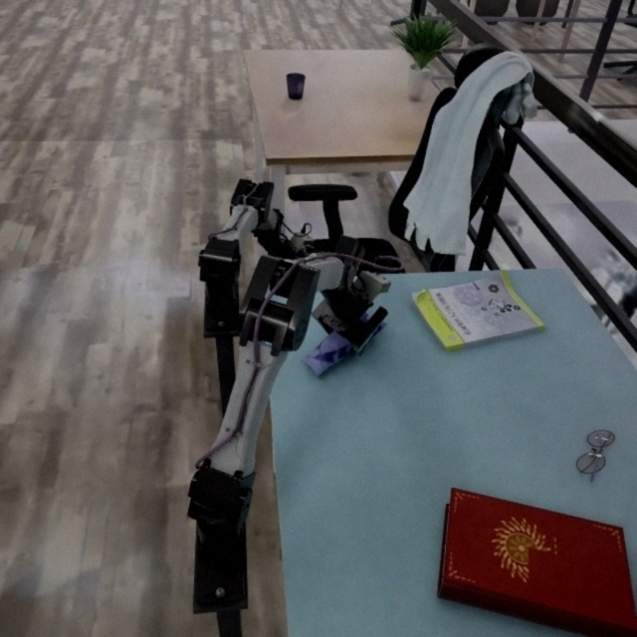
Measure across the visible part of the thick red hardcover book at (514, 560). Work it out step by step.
Physical size ~ 28.1 cm
Edge pixels: (442, 544), (631, 588)
Size in pixels = sqrt((631 - 442)**2 + (588 - 544)**2) = 194 px
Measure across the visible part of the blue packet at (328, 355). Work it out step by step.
Physical size ~ 5.4 cm
Edge pixels: (318, 344), (335, 362)
Size in pixels = sqrt((335 - 318)**2 + (362 - 344)**2) = 25 px
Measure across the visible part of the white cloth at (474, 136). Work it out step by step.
Physical size ~ 58.1 cm
Edge pixels: (418, 247), (517, 53)
Size in pixels = sqrt((517 - 418)**2 + (247 - 53)**2) = 218 px
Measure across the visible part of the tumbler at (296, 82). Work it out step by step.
Physical size ~ 11.3 cm
Edge pixels: (296, 72), (296, 100)
Size in pixels = 100 - 72 = 28 px
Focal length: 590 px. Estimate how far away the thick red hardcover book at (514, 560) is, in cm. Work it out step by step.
Depth = focal length * physical size / size in pixels = 590 * 28.1 / 194 = 85.5 cm
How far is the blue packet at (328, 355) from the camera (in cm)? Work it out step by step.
Depth = focal length * physical size / size in pixels = 590 * 5.4 / 25 = 127.4 cm
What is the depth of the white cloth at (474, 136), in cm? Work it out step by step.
Depth = focal length * physical size / size in pixels = 590 * 58.1 / 218 = 157.2 cm
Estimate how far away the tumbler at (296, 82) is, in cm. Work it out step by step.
Depth = focal length * physical size / size in pixels = 590 * 11.3 / 28 = 238.1 cm
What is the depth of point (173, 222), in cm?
305.5
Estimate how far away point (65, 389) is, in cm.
217.9
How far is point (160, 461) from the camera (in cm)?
196.4
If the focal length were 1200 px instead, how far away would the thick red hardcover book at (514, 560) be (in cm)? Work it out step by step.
Depth = focal length * physical size / size in pixels = 1200 * 28.1 / 194 = 173.8 cm
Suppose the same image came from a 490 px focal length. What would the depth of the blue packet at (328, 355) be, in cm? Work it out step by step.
Depth = focal length * physical size / size in pixels = 490 * 5.4 / 25 = 105.8 cm
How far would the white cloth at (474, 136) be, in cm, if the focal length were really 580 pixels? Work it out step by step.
Depth = focal length * physical size / size in pixels = 580 * 58.1 / 218 = 154.6 cm
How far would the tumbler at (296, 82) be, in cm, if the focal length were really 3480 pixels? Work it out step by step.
Depth = focal length * physical size / size in pixels = 3480 * 11.3 / 28 = 1404.4 cm
